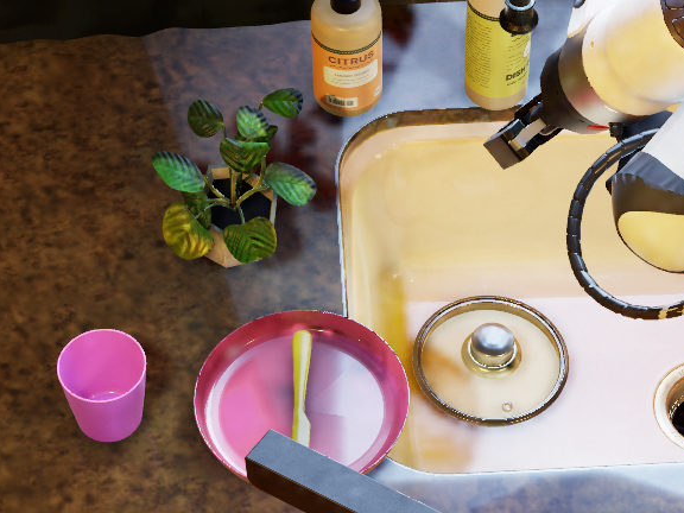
The small potted plant @ (x=248, y=230) lies at roughly 7 feet from the camera.
In camera coordinates, the glass pot lid @ (x=527, y=369) has a depth of 8 feet.
The direct distance between the orange hand soap bottle @ (x=341, y=75) and the yellow utensil @ (x=301, y=336) works out to 1 foot.
The scene depth at the yellow utensil @ (x=301, y=336) is 7 feet.
In camera coordinates, the surface at (x=45, y=175) has a depth of 8 feet.
Measured from the camera, the orange hand soap bottle @ (x=341, y=75) is 8 feet away.
In camera coordinates, the surface at (x=149, y=299) has a depth of 7 feet.
The range from the camera to the surface at (x=304, y=88) is 8 feet.
